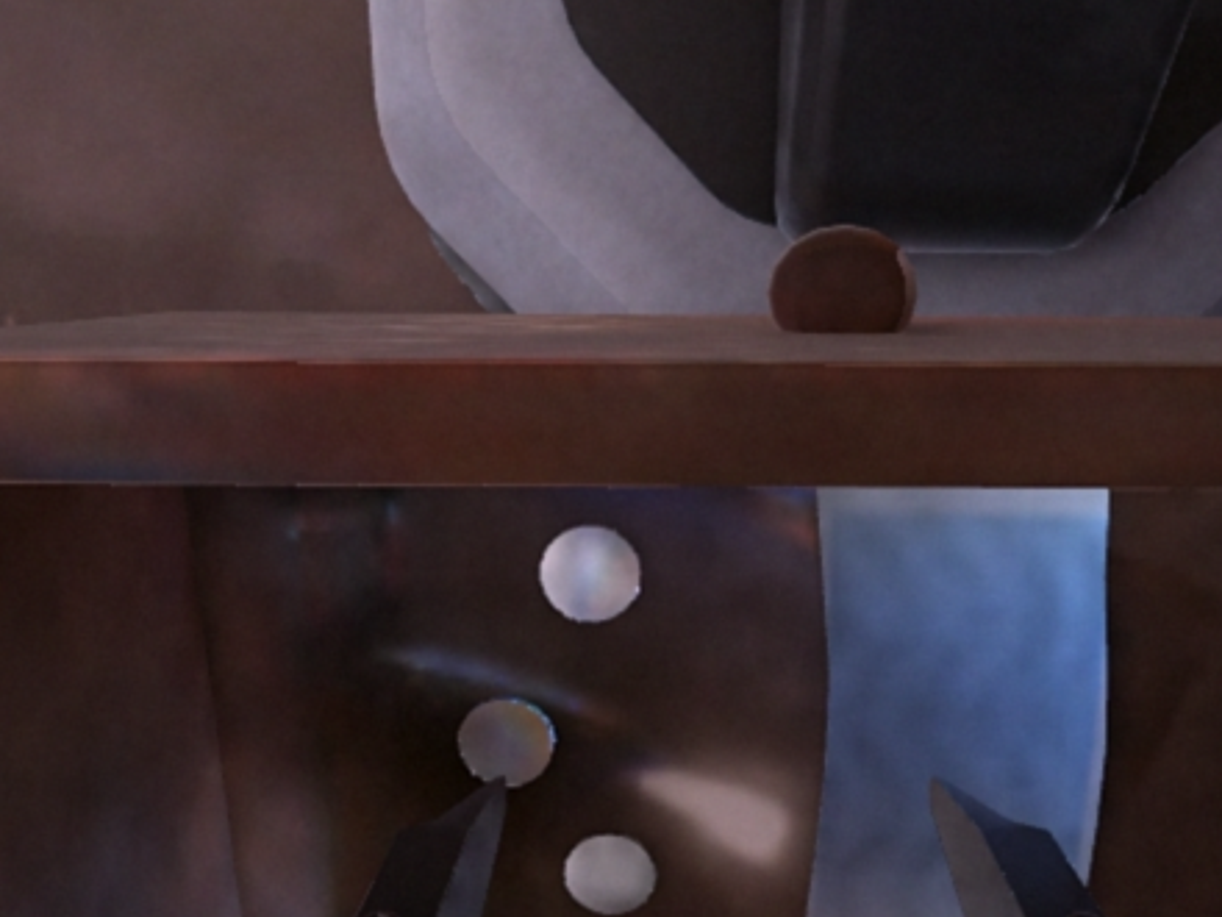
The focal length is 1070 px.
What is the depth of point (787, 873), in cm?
29.2
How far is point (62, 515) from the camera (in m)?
0.21
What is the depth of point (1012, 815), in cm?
27.8
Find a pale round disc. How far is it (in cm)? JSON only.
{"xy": [584, 590], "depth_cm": 26.6}
